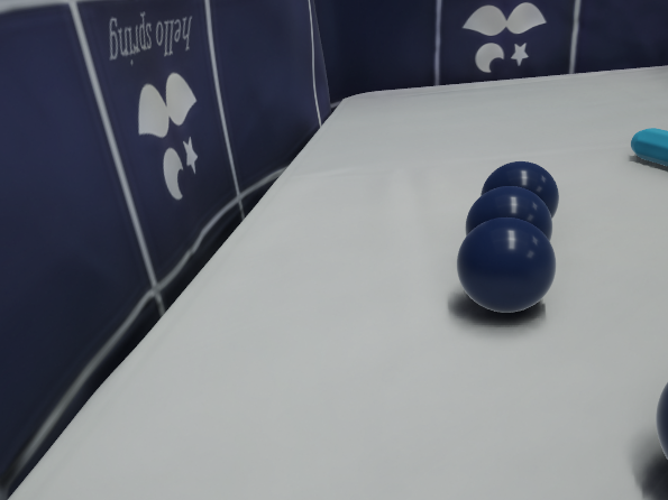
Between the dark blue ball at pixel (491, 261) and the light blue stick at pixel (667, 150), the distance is 19.9cm.
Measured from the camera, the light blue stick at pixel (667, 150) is 33.2cm away.
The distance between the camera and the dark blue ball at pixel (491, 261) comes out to 19.9cm.
